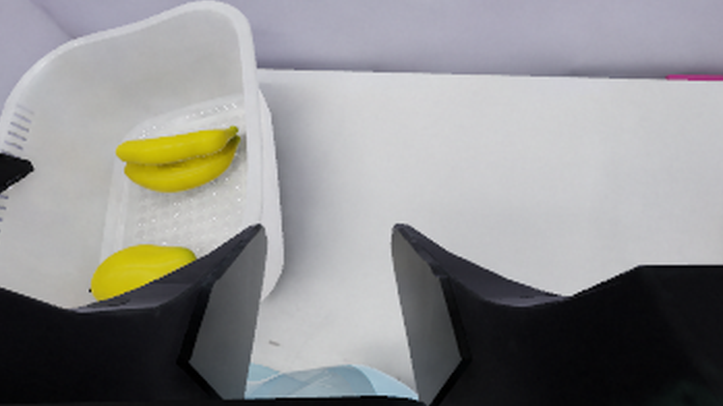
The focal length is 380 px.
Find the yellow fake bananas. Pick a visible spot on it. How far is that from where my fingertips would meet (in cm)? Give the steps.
Where the fingertips would meet: at (328, 221), depth ≈ 14.4 cm
Yellow fake bananas: at (160, 164), depth ≈ 47.8 cm
Forward = object depth - fingertip depth = 47.8 - 14.4 = 33.4 cm
Right of the fingertips ≈ -21.6 cm
Down from the fingertips ≈ -3.3 cm
Total distance = sqrt(forward^2 + right^2 + down^2) = sqrt(33.4^2 + (-21.6)^2 + (-3.3)^2) = 39.9 cm
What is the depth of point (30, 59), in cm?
56.4
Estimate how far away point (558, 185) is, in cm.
39.8
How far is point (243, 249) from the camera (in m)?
0.11
